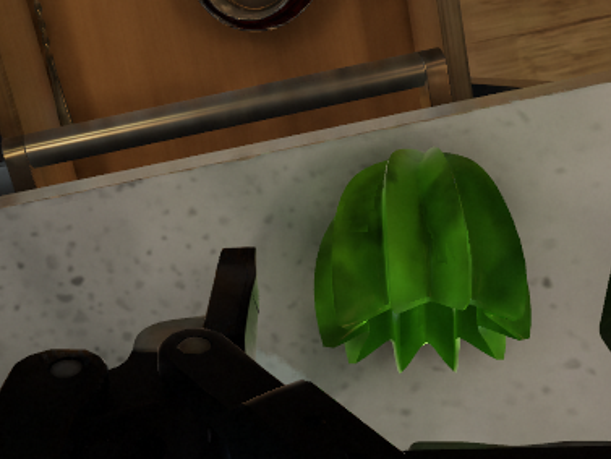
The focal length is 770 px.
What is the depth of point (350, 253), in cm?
19.1
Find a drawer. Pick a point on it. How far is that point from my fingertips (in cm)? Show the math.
Where the fingertips would meet: at (426, 272), depth ≈ 17.5 cm
Drawer: at (401, 75), depth ≈ 29.0 cm
Ahead = object depth - fingertip depth = 29.0 - 17.5 = 11.5 cm
Right of the fingertips ≈ 0.7 cm
Down from the fingertips ≈ -7.4 cm
Total distance = √(ahead² + right² + down²) = √(11.5² + 0.7² + (-7.4)²) = 13.7 cm
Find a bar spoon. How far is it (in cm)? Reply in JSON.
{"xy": [60, 102], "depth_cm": 50.7}
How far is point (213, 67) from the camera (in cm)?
51.1
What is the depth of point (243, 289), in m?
0.140
